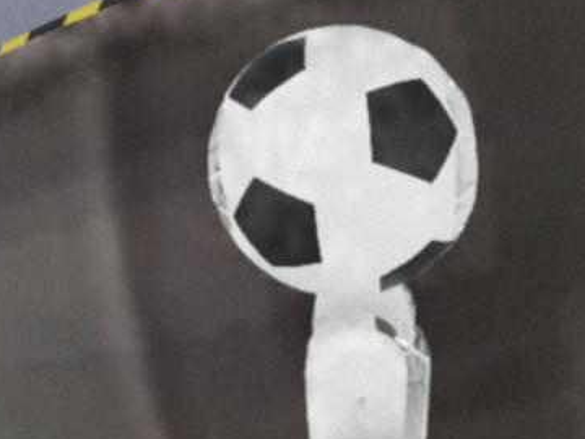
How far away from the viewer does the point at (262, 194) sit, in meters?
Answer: The point at (262, 194) sits about 0.10m away.
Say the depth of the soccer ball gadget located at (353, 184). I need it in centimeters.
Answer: Close to 9cm.
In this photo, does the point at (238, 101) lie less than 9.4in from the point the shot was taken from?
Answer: yep
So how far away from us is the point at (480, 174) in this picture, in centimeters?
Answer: It's 21cm away.
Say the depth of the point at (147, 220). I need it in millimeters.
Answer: Somewhere near 235mm.
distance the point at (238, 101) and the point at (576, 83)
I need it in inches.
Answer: My estimate is 6in.
